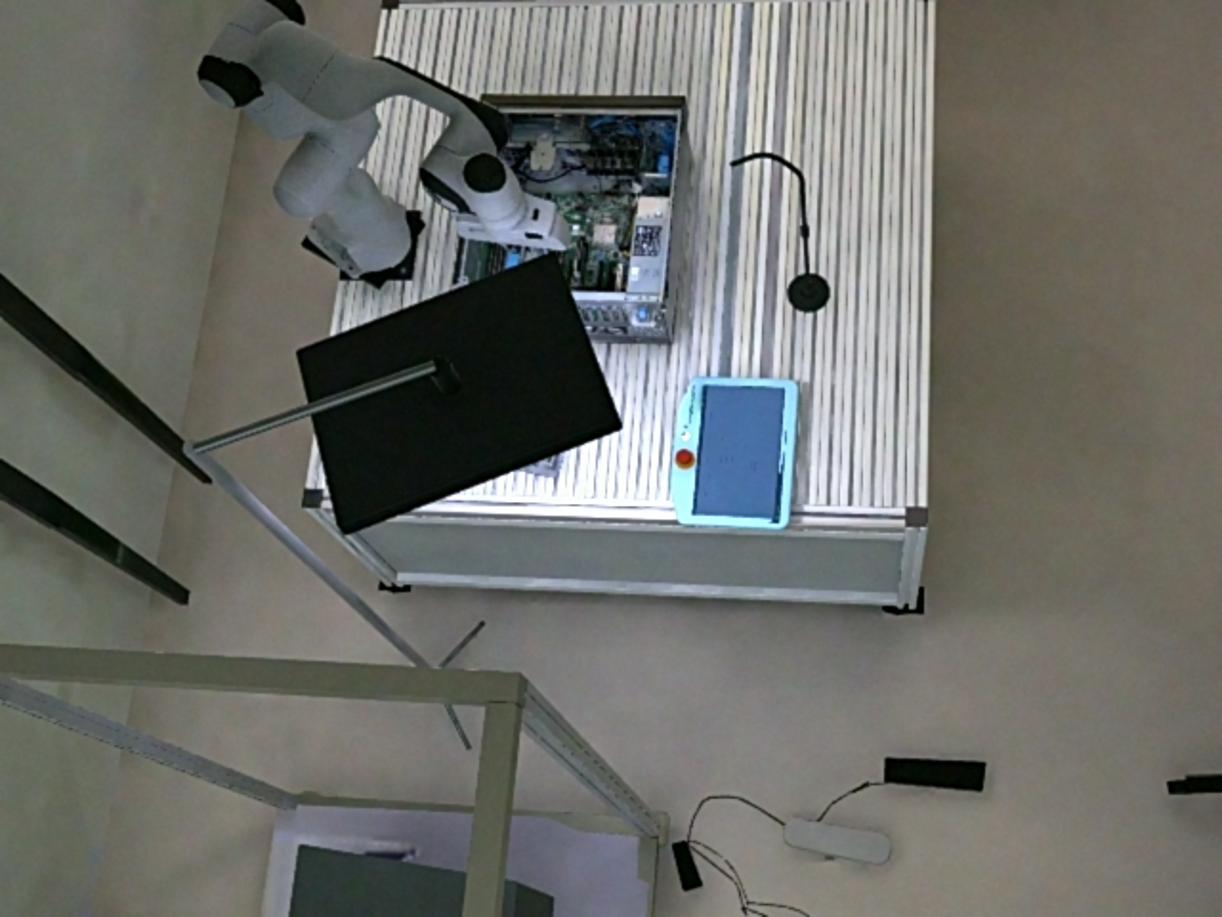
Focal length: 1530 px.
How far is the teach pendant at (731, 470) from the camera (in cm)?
305.0
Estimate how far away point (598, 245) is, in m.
3.100
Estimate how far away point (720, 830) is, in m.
3.357
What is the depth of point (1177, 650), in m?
3.346
